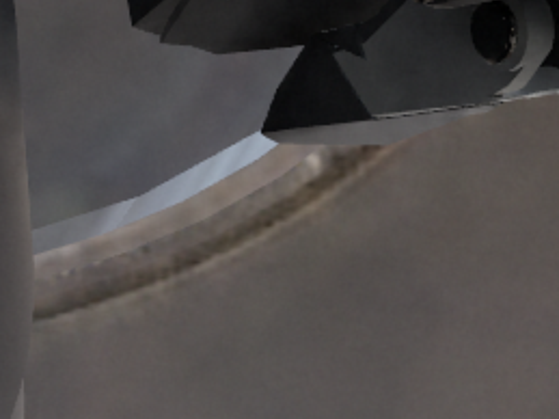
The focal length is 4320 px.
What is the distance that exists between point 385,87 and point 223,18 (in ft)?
0.088

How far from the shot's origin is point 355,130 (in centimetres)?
54.0

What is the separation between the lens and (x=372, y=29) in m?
0.527

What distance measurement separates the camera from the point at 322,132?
541 mm

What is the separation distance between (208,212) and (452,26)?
9.1 centimetres

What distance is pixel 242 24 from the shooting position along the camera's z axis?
54.6 cm

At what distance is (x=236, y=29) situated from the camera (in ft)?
1.792

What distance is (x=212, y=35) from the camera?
0.545 metres

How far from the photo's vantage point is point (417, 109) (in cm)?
52.2

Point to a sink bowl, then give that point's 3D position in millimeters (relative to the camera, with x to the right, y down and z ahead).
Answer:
[279, 167], at (0, -6, 601)

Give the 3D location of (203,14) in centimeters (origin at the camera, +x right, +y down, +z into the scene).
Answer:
(-0.9, -2.4, 53.8)

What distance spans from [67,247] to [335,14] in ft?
0.205

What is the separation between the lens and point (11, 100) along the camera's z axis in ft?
1.176

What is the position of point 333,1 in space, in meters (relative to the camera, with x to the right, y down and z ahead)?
(0.007, -0.027, 0.551)
